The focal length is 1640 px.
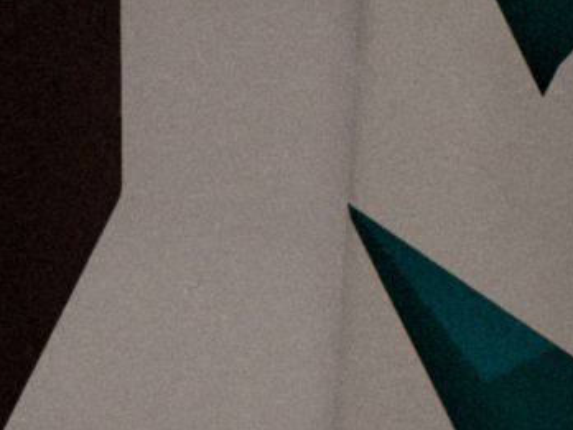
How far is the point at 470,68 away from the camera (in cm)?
21.0

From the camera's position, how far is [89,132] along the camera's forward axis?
0.375ft

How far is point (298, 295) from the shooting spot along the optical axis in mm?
253

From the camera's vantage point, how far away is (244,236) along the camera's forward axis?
9.79 inches

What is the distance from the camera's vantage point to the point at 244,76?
232 mm

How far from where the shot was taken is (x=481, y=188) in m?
0.217

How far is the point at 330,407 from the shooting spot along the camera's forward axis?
0.266 meters

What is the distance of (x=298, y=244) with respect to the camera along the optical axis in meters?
0.248
